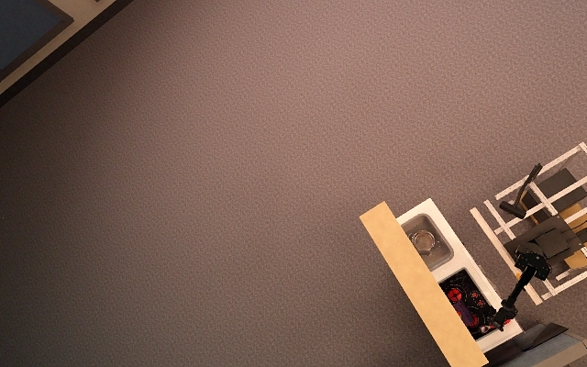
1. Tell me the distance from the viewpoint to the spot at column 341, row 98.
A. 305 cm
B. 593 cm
A
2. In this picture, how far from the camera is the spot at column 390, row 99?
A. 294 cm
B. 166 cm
A
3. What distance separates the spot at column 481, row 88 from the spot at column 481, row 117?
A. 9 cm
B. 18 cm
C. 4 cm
B
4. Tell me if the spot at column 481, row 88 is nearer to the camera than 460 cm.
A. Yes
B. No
A
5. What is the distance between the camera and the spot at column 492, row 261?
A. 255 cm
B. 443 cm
A
